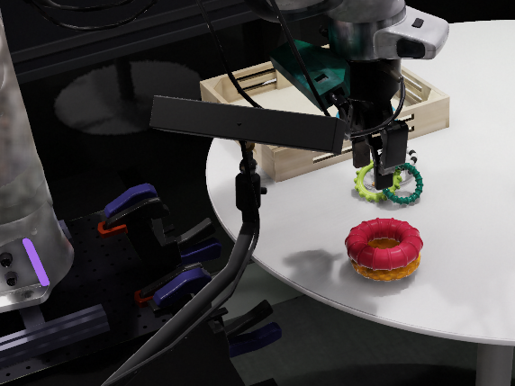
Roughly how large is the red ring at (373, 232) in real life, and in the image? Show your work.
Actual size: about 9.6 cm
Edge pixels: (345, 244), (422, 244)
Size in the image = 422 - 345 = 77 px
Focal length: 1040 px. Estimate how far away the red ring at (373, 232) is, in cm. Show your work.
Depth = focal length * actual size / size in the image = 1040 * 9.6 / 77 = 129.7 cm
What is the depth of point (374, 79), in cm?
117.7
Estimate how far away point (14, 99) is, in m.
1.20
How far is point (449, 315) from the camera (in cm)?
123.2
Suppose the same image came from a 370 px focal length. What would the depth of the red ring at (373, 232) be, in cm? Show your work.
Depth = focal length * actual size / size in the image = 370 * 9.6 / 77 = 46.1 cm
